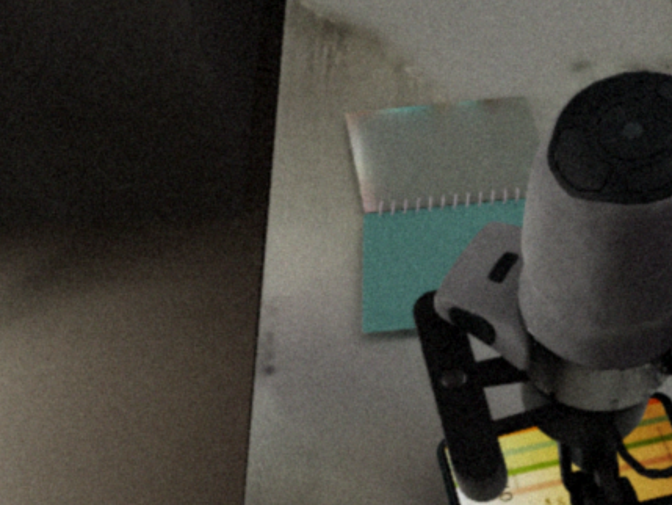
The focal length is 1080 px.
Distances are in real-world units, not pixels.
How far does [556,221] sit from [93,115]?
1.994m

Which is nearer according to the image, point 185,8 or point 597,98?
point 597,98

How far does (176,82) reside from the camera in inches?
88.78

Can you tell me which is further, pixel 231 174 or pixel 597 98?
pixel 231 174

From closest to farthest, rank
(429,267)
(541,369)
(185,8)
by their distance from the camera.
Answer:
1. (541,369)
2. (429,267)
3. (185,8)

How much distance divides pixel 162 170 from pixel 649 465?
1885 millimetres

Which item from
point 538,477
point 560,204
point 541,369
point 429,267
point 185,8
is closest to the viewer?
point 560,204

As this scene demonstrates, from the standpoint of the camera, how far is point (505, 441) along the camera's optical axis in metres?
0.748

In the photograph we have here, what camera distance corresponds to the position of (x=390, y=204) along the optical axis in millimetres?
976

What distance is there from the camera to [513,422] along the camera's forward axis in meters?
0.582

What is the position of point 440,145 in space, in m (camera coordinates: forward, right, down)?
(1.013, 0.098, -0.101)

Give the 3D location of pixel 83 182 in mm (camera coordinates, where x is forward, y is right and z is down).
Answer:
(2526, -582, -161)

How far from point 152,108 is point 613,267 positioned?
6.404 ft

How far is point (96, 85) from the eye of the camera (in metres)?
2.269

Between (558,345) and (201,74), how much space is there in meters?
1.792

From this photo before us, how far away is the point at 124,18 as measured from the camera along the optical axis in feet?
6.947

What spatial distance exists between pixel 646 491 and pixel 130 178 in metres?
1.942

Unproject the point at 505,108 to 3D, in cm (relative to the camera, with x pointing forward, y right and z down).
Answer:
(103.3, 16.2, -13.7)

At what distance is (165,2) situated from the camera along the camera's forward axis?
208.3 cm

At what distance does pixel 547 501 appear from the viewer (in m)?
0.721

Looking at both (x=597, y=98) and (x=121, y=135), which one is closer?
(x=597, y=98)

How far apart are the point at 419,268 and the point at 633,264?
47.3 cm

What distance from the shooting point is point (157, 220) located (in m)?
2.635
